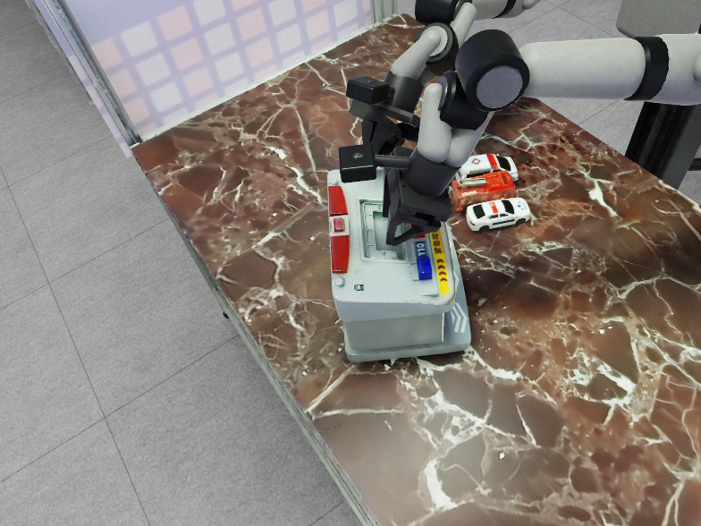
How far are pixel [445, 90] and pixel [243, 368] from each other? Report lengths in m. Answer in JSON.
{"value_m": 1.26}

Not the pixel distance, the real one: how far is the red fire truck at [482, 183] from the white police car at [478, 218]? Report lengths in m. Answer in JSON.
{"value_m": 0.06}

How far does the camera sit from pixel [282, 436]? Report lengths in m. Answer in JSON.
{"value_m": 1.55}

